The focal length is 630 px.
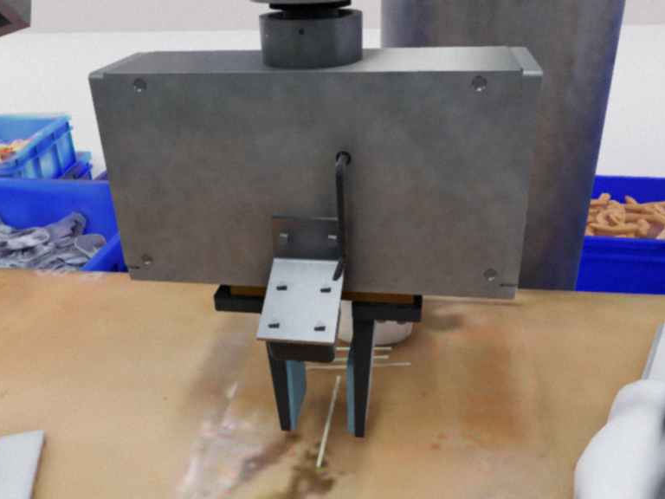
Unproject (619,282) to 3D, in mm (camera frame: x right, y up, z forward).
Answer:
(666, -77, 1492)

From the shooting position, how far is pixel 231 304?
25.7cm

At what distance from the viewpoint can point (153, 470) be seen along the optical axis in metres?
0.279

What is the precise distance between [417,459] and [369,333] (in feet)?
0.220

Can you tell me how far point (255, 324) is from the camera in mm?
381

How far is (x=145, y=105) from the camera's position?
0.722 ft

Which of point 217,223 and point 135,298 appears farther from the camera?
point 135,298

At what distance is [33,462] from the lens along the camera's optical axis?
0.914 ft

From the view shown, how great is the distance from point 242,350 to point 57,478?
116mm

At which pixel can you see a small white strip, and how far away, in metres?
(7, 469), 0.275 metres

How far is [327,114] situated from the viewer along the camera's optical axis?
21.2 centimetres

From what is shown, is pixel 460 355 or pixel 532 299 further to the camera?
pixel 532 299

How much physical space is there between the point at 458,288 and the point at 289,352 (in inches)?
2.60

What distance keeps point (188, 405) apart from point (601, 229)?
1463 mm

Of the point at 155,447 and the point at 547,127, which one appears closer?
the point at 155,447

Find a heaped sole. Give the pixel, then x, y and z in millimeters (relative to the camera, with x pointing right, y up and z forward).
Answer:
(17, 243), at (-431, 9, 857)

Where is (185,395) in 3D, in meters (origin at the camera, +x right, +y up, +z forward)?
(-0.076, -0.075, 0.324)

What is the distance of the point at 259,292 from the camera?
9.99 inches

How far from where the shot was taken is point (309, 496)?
0.863 feet
